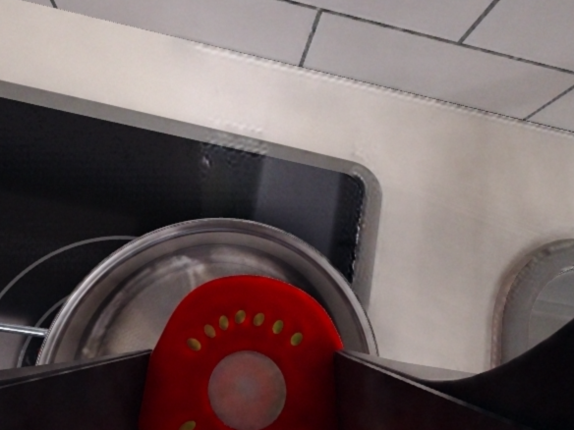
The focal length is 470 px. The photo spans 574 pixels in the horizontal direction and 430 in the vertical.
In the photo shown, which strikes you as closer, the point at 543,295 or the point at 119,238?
the point at 119,238

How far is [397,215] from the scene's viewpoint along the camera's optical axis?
7.37 inches

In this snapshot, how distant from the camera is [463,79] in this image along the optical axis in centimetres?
18.5

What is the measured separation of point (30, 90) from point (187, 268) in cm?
8.7

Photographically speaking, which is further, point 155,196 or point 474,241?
point 474,241

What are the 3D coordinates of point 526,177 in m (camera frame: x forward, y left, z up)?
(0.201, -0.100, 0.016)

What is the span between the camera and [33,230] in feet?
0.524

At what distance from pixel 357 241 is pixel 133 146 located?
0.090 meters

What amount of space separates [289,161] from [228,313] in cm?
8.0

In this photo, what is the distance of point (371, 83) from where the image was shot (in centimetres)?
19.9

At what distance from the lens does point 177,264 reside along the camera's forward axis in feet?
0.535

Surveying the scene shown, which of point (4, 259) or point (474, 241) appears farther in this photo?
point (474, 241)

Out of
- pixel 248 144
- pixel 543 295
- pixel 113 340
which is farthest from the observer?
pixel 543 295

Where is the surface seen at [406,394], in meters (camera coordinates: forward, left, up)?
(0.057, -0.014, -0.022)

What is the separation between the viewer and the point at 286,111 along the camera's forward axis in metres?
0.190

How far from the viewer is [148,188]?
16.9cm

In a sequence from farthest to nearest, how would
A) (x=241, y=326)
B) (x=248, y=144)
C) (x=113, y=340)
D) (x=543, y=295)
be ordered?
(x=543, y=295) → (x=248, y=144) → (x=113, y=340) → (x=241, y=326)

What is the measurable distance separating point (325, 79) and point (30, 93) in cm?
11.3

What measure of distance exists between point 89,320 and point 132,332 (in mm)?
14

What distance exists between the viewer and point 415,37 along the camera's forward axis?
0.167 m

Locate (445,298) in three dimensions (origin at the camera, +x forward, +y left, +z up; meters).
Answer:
(0.182, -0.061, -0.032)

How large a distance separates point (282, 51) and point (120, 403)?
0.473 ft

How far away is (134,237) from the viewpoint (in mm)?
164
